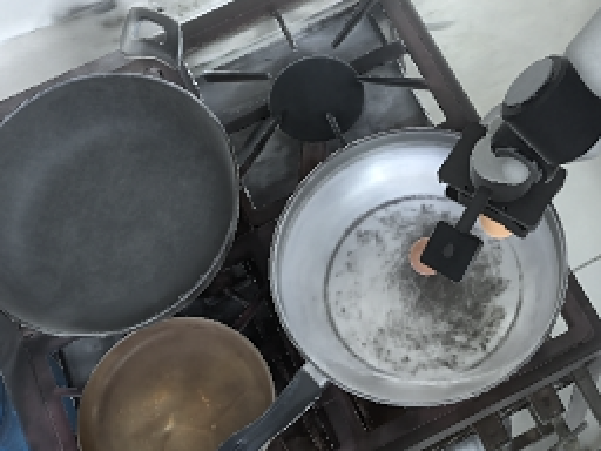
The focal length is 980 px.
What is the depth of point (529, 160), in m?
0.76
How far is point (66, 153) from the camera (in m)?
1.21
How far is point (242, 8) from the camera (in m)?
1.31
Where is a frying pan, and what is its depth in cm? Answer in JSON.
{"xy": [174, 374], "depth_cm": 112.8}
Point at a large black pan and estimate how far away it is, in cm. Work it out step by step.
Pixel: (85, 196)
Endpoints: (98, 73), (98, 337)
Apparent size = 337 - 73 = 264 px
Real size ~ 31.2 cm
Distance from the camera = focal length * real size / apparent size = 980 * 31.2 / 264 = 115.8 cm
